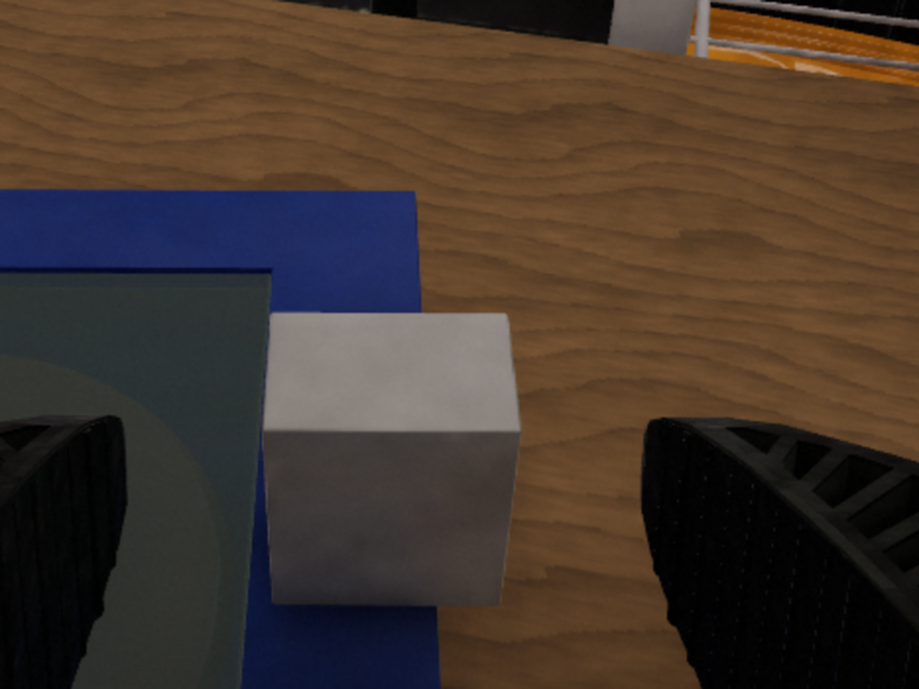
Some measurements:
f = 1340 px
TCP lateral offset to the point at (355, 162) = 2 millimeters left
the point at (888, 229) sideways correction = 77 millimeters right
hand lateral shift for the point at (229, 187) = 21 millimeters left
fingers to the point at (888, 229) forward along the gripper's axis = 98 millimeters
remaining fingertip advance to the point at (355, 162) = 114 millimeters
